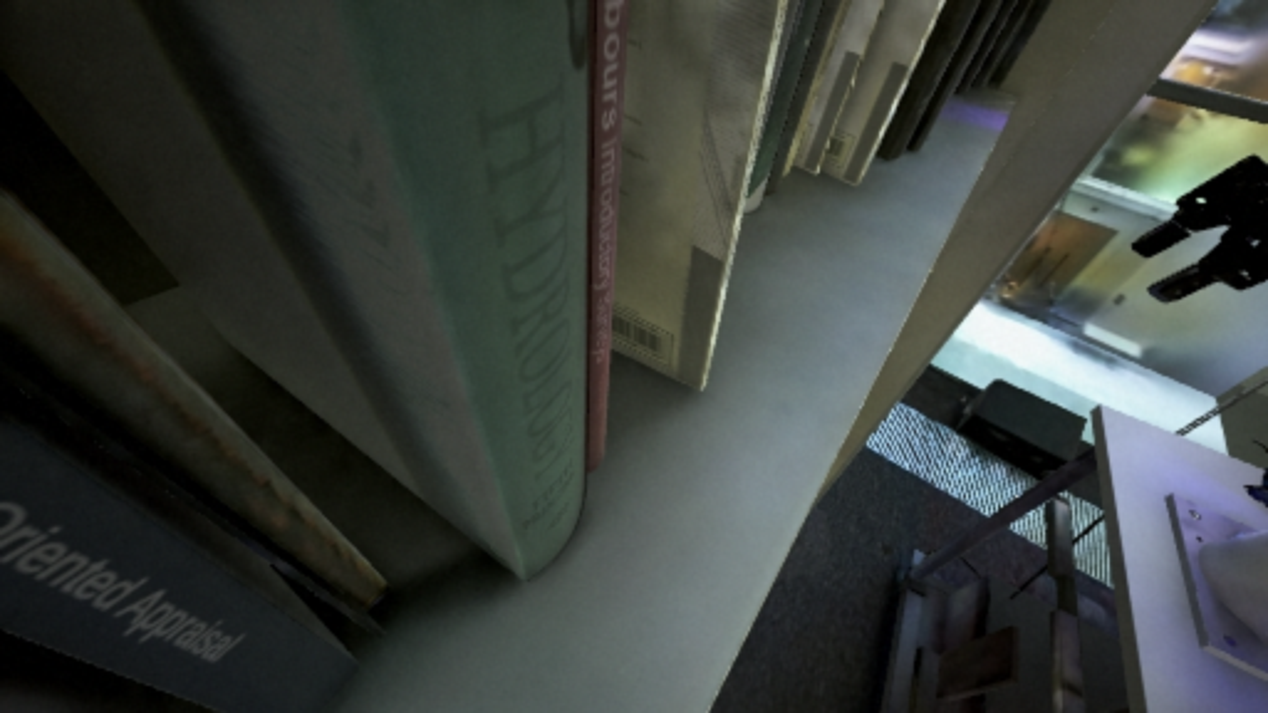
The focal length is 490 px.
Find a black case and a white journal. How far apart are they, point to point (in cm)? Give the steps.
Black case: pixel (1024, 441), depth ≈ 167.5 cm
White journal: pixel (870, 122), depth ≈ 38.9 cm
Difference in the image plane ≈ 125.4 cm
Depth difference = 167.5 − 38.9 = 128.6 cm
Distance = √(difference in the image plane² + depth difference²) = √(125.4² + 128.6²) = 179.6 cm
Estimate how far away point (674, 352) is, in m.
0.22
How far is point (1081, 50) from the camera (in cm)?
62.1
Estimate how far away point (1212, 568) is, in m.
0.67
